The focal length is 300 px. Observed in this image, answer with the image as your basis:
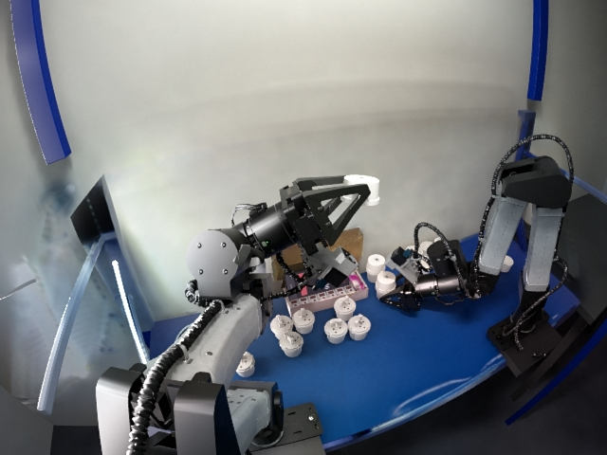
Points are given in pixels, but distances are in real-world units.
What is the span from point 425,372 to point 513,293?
373 millimetres

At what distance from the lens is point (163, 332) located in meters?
0.66

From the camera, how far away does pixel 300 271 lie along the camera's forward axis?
2.285ft

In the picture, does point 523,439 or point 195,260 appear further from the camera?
point 523,439

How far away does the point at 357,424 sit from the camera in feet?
1.52

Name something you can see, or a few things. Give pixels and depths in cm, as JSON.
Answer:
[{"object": "white cup", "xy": [368, 180], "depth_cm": 35.4}]

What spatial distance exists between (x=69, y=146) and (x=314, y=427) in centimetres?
68.0

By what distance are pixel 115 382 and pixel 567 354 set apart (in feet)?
6.35

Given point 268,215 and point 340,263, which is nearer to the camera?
point 268,215

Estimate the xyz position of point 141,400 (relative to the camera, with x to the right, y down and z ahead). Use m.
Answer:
(-0.088, 0.094, 0.127)

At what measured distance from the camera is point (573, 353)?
1.07 metres

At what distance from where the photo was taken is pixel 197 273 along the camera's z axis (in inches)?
11.22

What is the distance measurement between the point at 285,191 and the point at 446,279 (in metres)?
0.42

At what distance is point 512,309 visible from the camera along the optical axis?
2.060 feet

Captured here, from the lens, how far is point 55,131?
376 millimetres

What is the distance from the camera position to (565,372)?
630mm

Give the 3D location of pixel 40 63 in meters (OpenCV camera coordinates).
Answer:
(-0.440, -0.275, 0.304)

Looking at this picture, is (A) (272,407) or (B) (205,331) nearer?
(B) (205,331)
